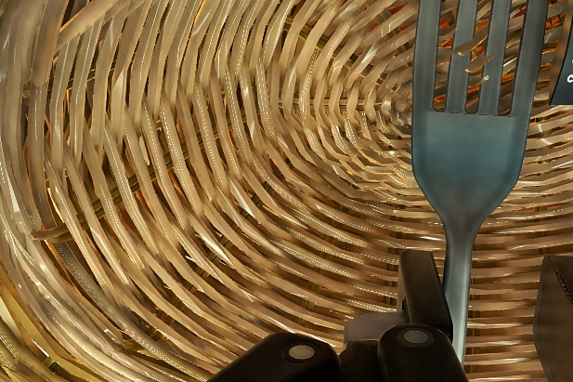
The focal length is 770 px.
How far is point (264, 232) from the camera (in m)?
0.185
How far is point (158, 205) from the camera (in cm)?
15.7
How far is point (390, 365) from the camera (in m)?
0.116
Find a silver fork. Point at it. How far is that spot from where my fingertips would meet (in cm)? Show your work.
Where the fingertips would meet: at (481, 293), depth ~ 17.0 cm
Silver fork: at (482, 159), depth ~ 16.2 cm
Ahead = object depth - fingertip depth = 16.2 - 17.0 = -0.8 cm
Right of the fingertips ~ -0.1 cm
Down from the fingertips ~ -2.9 cm
Straight-line distance = sqrt(ahead**2 + right**2 + down**2) = sqrt((-0.8)**2 + (-0.1)**2 + (-2.9)**2) = 3.0 cm
